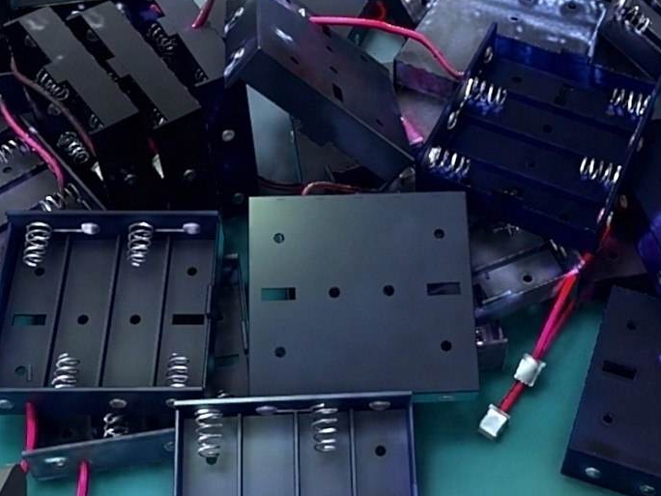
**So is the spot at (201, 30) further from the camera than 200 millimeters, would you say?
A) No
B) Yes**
B)

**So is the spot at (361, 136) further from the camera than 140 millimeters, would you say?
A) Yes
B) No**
A)

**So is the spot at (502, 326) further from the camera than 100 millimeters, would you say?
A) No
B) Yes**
B)

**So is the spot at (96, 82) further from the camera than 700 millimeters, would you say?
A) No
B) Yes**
A)

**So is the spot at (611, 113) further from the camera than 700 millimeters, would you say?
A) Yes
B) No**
B)

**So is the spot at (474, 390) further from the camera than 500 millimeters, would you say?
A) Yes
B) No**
B)

